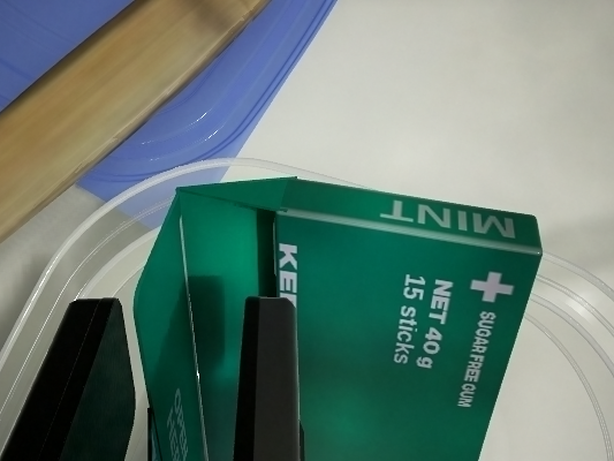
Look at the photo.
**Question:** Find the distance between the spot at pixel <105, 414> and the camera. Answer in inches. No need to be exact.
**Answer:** ~3 inches

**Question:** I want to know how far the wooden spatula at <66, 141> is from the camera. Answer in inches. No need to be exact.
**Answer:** ~7 inches

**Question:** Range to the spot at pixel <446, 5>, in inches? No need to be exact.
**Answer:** ~8 inches

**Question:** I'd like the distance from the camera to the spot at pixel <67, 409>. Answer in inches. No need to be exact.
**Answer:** ~3 inches

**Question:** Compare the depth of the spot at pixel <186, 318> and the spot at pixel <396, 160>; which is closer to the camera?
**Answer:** The spot at pixel <186, 318>

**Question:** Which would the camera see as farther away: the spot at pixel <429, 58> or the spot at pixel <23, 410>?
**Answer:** The spot at pixel <429, 58>

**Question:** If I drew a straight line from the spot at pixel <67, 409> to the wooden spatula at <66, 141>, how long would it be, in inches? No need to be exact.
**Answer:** ~5 inches

